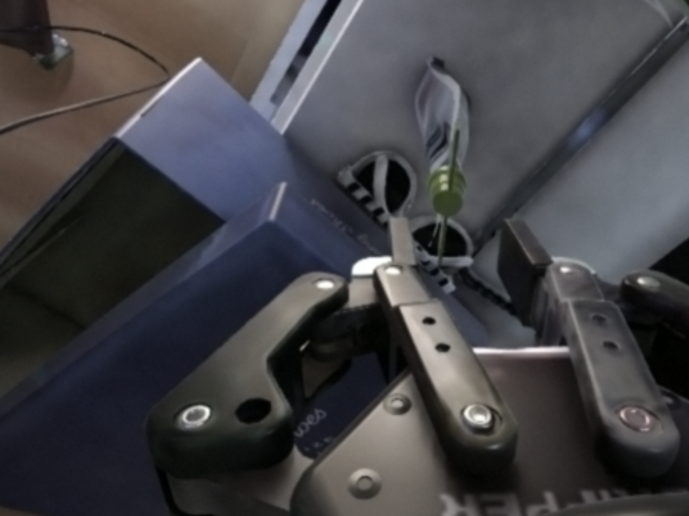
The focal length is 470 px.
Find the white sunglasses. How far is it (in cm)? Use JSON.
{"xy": [391, 178], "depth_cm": 32.9}
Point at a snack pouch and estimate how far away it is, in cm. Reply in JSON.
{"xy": [446, 103], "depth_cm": 22.2}
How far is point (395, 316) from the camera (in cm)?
10.1
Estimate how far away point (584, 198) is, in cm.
34.5
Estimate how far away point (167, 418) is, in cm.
8.0
